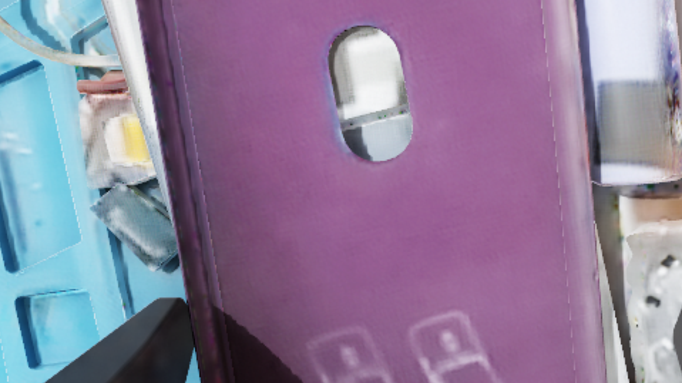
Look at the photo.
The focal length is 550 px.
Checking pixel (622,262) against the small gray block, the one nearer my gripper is pixel (622,262).
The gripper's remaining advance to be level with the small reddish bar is 2.9 cm.
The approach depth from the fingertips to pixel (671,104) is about 2.1 cm.
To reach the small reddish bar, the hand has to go left.
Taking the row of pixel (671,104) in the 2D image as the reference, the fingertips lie below it.
